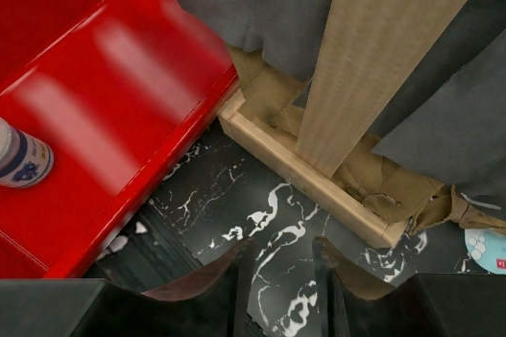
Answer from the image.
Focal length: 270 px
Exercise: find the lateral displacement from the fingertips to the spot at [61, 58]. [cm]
left by 31.3 centimeters

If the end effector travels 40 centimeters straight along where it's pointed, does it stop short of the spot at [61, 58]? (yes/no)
no

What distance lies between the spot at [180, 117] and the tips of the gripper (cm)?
27.2 centimeters

